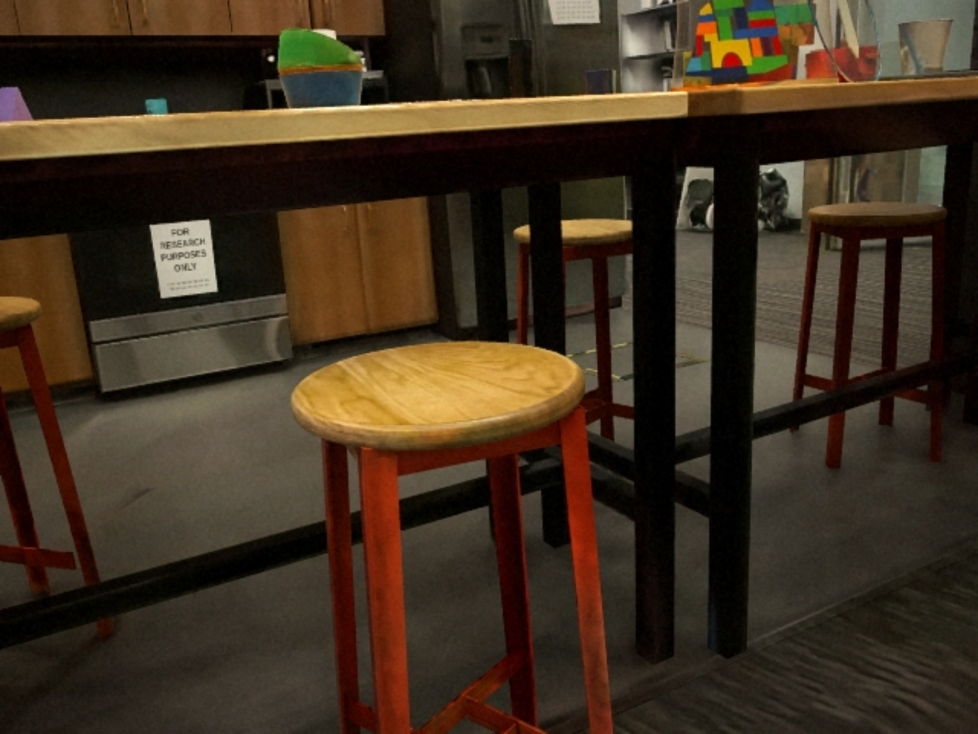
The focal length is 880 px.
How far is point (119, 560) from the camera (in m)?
2.034
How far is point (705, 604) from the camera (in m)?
1.716
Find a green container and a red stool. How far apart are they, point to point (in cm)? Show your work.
Green container: at (292, 55), depth ≈ 116.7 cm
Red stool: at (430, 390), depth ≈ 95.2 cm
Offset in the image plane ≈ 48.2 cm
Depth offset = 116.7 - 95.2 = 21.5 cm
Total distance = √(offset in the image plane² + depth offset²) = √(48.2² + 21.5²) = 52.8 cm
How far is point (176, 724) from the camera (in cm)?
145.6
